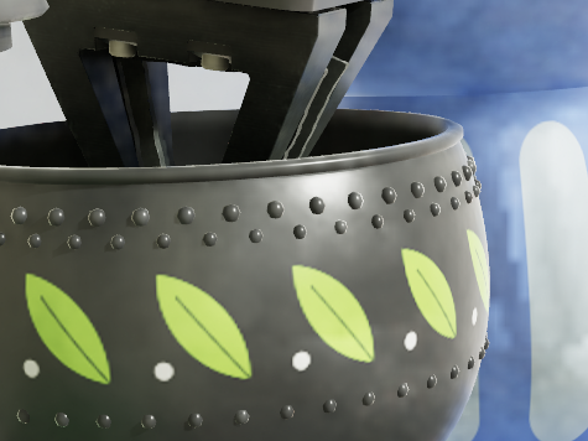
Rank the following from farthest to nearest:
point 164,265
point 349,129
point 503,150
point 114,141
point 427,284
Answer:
point 503,150, point 349,129, point 114,141, point 427,284, point 164,265

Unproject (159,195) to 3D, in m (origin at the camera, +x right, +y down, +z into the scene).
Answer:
(-0.026, -0.005, 0.359)

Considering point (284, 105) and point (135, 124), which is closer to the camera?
point (284, 105)

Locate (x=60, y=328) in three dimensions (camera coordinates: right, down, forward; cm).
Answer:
(-4.5, 2.1, 36.1)

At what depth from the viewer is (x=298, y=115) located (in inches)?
15.85

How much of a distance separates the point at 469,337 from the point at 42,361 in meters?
0.09

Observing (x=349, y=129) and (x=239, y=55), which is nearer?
(x=239, y=55)

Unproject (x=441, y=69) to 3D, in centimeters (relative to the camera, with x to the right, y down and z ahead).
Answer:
(3.9, -4.0, 50.5)

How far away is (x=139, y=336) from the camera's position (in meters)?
0.36

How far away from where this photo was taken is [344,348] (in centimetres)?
36.7

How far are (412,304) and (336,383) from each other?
0.077 ft

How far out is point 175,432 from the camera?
36.2 centimetres

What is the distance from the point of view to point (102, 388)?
36.1cm

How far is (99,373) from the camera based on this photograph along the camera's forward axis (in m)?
0.36

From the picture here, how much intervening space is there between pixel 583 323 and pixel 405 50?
0.309 ft

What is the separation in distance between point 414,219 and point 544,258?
0.497 ft

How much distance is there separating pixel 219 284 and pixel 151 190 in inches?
0.87

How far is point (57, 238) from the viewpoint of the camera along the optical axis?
361 millimetres

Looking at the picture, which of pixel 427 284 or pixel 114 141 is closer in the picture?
pixel 427 284

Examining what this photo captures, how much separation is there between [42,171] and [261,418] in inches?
2.49

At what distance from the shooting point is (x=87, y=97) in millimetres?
405

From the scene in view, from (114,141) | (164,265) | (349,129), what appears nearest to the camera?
(164,265)

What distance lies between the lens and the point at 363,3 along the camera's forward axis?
41.7 centimetres
